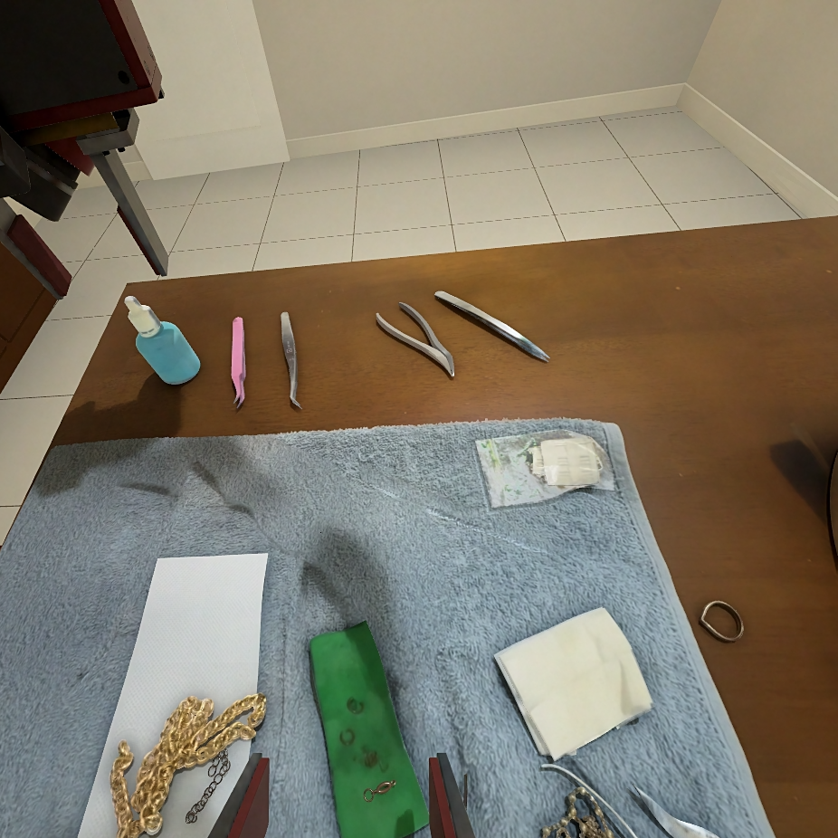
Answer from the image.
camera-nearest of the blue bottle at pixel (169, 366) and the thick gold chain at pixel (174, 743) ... thick gold chain
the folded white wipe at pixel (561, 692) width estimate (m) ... 0.060
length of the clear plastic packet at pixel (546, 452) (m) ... 0.073
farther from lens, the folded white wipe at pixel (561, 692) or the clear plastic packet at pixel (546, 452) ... clear plastic packet
